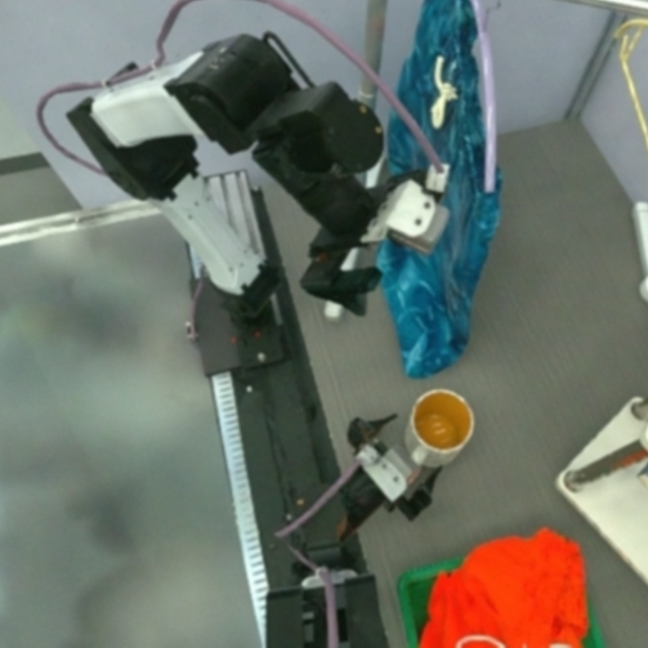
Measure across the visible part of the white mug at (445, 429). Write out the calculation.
Actual size ≈ 9.8 cm
Endpoints: (405, 429), (472, 429)
Apparent size = 472 - 405 = 67 px
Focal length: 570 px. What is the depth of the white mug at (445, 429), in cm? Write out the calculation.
Distance = focal length · actual size / apparent size = 570 · 9.8 / 67 = 83.4 cm
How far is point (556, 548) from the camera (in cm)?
73.8
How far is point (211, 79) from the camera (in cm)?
44.2
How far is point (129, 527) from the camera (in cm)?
81.8
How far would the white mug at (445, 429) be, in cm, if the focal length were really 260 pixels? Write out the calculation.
Distance = focal length · actual size / apparent size = 260 · 9.8 / 67 = 38.0 cm
